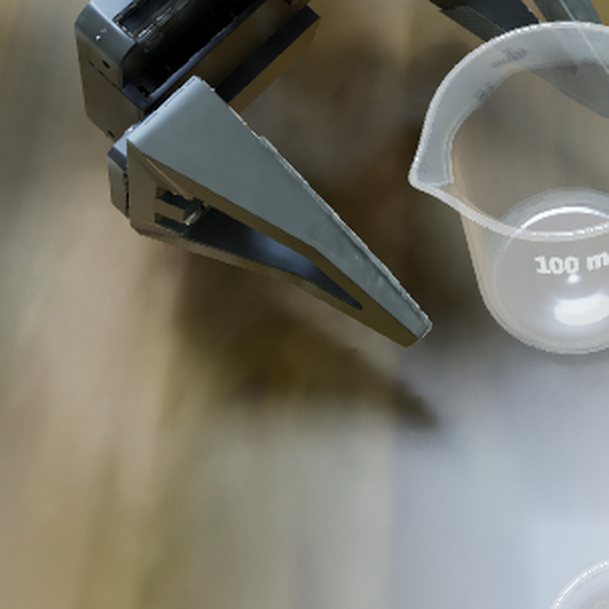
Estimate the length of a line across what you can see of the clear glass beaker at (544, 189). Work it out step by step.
Actual span ≈ 8.1 cm
Endpoints: (518, 337), (575, 22)
Apparent span = √((575 − 518)² + (337 − 22)²) = 320 px
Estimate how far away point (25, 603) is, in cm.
29.4
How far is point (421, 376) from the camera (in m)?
0.306
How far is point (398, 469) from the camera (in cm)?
29.4
